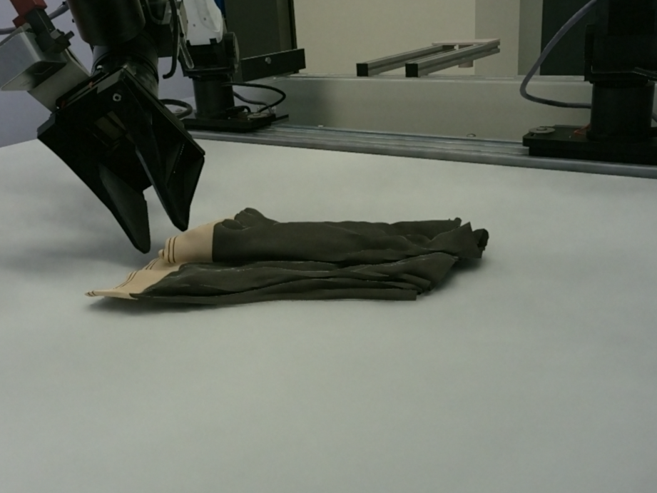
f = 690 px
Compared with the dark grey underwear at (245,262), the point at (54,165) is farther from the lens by 39.7 cm.
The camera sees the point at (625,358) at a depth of 37.4 cm.
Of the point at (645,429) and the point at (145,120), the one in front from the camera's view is the point at (645,429).
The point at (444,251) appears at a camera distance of 48.4 cm.
